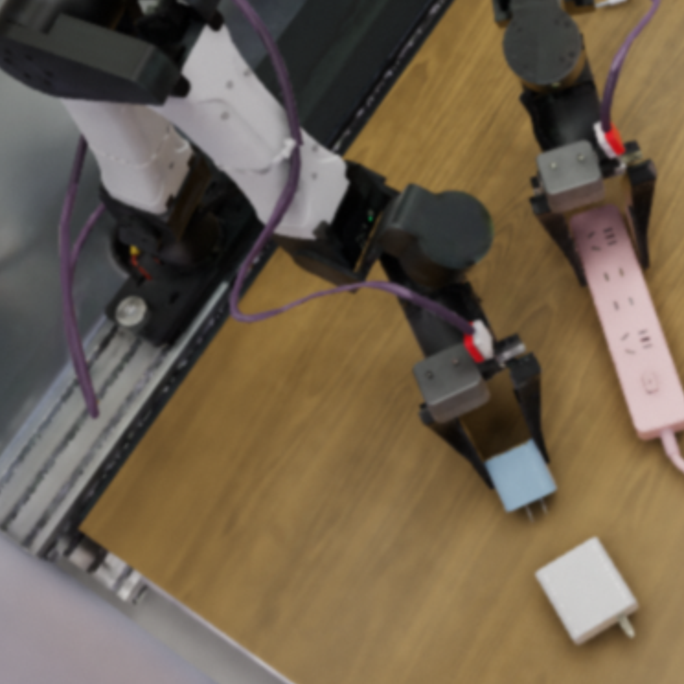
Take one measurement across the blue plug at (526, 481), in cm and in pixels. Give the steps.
Actual span: about 4.2 cm
Edges: (500, 494), (549, 471)
Span in the image = sqrt((549 - 500)^2 + (494 - 471)^2) = 54 px
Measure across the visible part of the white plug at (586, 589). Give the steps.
Actual span: about 6.1 cm
Edges: (564, 553), (608, 626)
Span in the image = sqrt((608 - 564)^2 + (626 - 553)^2) = 85 px
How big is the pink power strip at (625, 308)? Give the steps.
Actual span: about 22.1 cm
Edges: (592, 209), (674, 454)
Span in the image = sqrt((674 - 592)^2 + (454 - 209)^2) = 258 px
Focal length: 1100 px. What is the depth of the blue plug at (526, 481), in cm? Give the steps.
Distance from the camera = focal length * actual span / span in the image = 1100 * 4.2 / 54 = 85.6 cm
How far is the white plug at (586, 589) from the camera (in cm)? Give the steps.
Distance from the camera = focal length * actual span / span in the image = 1100 * 6.1 / 85 = 78.9 cm
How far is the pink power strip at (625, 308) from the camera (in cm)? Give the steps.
Distance from the camera = focal length * actual span / span in the image = 1100 * 22.1 / 258 = 94.2 cm
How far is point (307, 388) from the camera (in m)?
0.963
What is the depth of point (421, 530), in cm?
88.7
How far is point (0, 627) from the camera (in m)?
0.630
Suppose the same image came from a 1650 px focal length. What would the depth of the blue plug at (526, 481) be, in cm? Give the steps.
Distance from the camera = focal length * actual span / span in the image = 1650 * 4.2 / 54 = 128.3 cm
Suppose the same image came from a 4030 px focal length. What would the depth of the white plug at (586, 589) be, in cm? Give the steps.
Distance from the camera = focal length * actual span / span in the image = 4030 * 6.1 / 85 = 289.2 cm
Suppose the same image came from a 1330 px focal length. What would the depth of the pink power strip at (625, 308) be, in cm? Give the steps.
Distance from the camera = focal length * actual span / span in the image = 1330 * 22.1 / 258 = 113.9 cm
